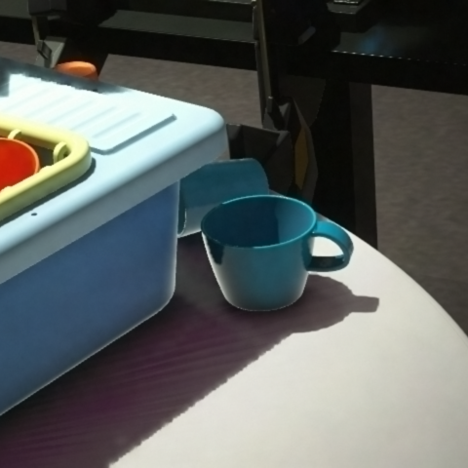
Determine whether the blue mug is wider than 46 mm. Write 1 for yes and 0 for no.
1
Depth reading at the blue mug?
About 766 mm
